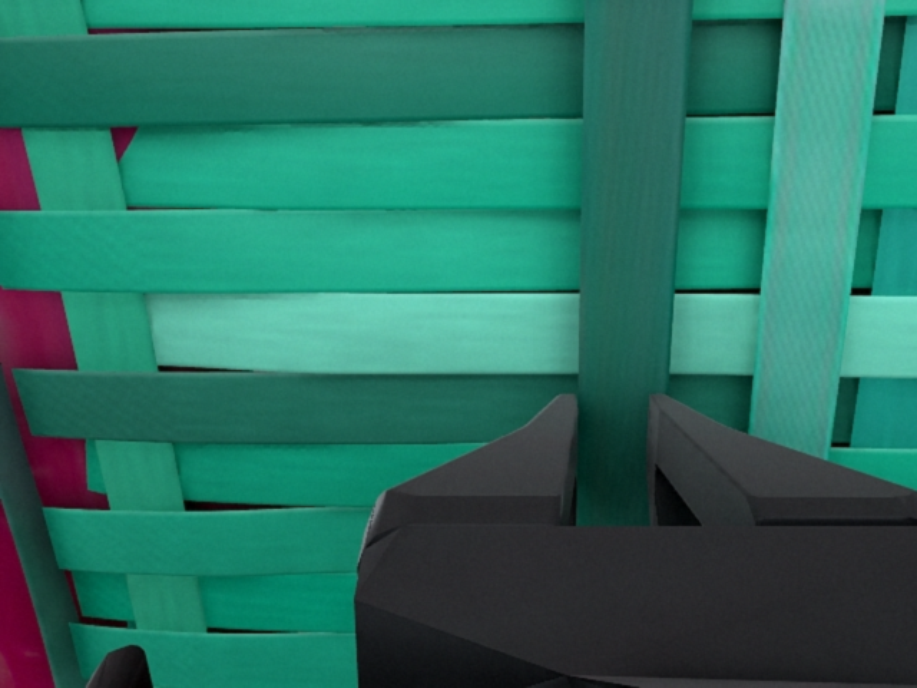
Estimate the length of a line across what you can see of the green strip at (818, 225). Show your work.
Actual size ≈ 1.6 cm
Edges: (766, 219), (857, 230)
Size in pixels = sqrt((857 - 766)^2 + (230 - 219)^2) = 92 px
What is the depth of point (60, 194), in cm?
18.9
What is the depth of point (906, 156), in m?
0.172
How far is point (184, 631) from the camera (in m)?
0.229
